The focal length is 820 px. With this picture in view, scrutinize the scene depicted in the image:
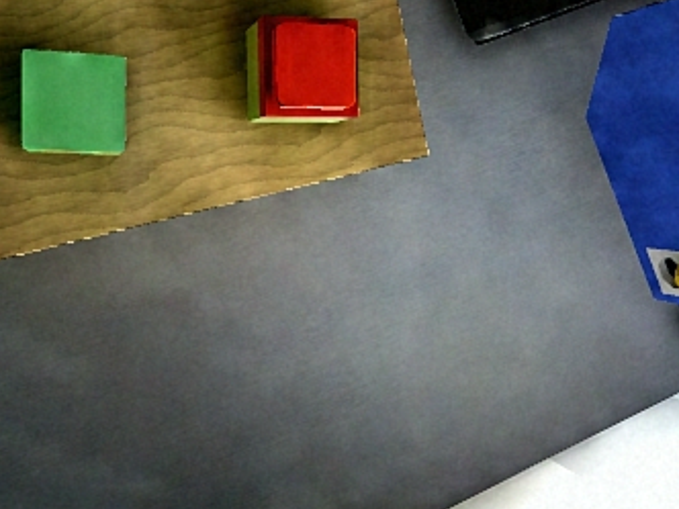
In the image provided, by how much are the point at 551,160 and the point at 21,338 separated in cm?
26.0

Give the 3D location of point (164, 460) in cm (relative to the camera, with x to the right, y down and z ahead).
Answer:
(-7.7, 9.1, 36.1)

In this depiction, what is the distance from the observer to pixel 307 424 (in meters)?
0.38

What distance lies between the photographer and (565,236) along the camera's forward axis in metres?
0.41

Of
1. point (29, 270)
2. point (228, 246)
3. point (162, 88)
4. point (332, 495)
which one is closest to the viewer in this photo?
point (162, 88)

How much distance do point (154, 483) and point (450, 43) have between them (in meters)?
0.24

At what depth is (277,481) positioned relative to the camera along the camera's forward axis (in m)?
0.38

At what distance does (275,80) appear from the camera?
0.26 metres

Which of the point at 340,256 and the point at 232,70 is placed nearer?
the point at 232,70

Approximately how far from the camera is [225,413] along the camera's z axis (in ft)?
1.21

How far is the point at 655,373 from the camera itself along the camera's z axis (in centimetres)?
43.7

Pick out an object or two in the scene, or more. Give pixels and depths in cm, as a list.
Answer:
- green cube block (82, 99): 24.3 cm

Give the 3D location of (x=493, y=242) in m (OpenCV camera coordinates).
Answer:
(0.076, -0.006, 0.401)

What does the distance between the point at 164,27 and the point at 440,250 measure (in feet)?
0.57

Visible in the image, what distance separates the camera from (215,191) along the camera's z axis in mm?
287

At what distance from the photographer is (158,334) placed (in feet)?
1.17

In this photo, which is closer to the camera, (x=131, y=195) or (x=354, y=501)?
(x=131, y=195)

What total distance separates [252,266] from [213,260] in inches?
0.70
